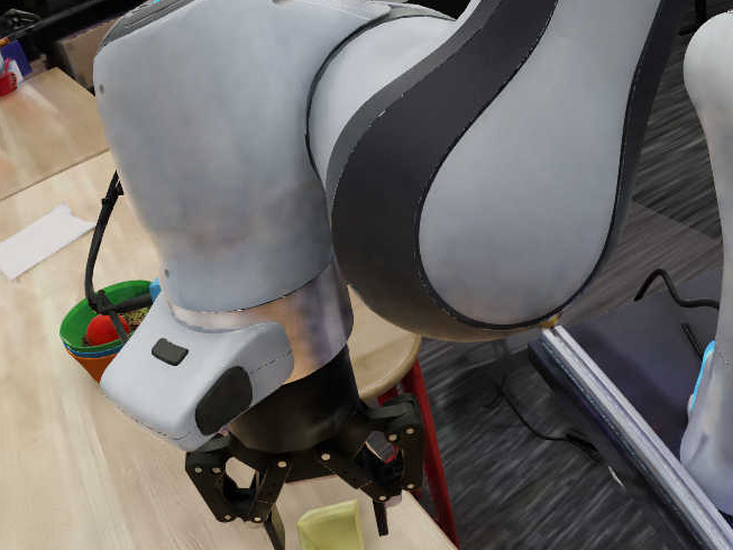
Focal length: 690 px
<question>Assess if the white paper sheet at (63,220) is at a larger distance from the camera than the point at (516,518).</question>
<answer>No.</answer>
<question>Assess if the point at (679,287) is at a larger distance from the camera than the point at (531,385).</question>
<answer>No.</answer>
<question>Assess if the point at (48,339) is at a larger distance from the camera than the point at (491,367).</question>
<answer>No.</answer>
